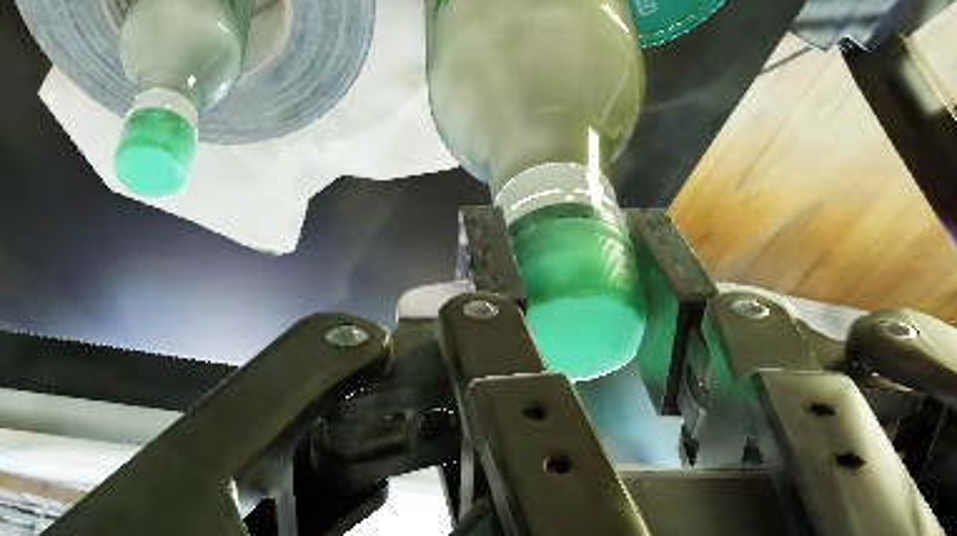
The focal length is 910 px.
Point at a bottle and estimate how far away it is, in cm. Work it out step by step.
Position in the image: (494, 83)
Edges: (426, 33), (636, 27)
Apparent span = sqrt((636 - 426)**2 + (33 - 27)**2) = 210 px
True span ~ 4.5 cm
Depth = focal length * true span / apparent span = 910 * 4.5 / 210 = 19.5 cm
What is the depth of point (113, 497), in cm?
9.1
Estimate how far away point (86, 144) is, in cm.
50.0
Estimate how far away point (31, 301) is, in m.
0.62
